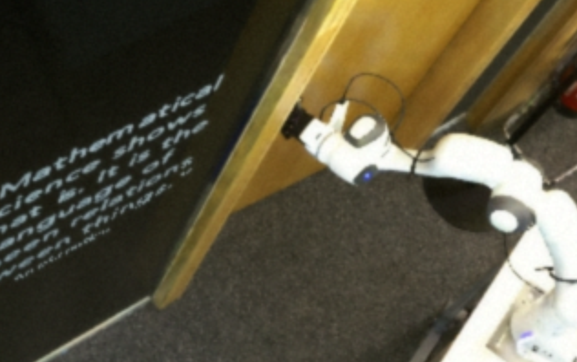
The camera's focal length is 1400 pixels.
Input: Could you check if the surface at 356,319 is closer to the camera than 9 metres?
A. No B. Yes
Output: B
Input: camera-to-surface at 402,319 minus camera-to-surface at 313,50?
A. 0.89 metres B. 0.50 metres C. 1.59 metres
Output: C
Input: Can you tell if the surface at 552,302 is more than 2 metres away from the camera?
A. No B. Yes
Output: B
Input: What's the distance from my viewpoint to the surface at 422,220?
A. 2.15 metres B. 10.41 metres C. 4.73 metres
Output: C
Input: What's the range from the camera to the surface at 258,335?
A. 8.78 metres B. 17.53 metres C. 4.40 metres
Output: C
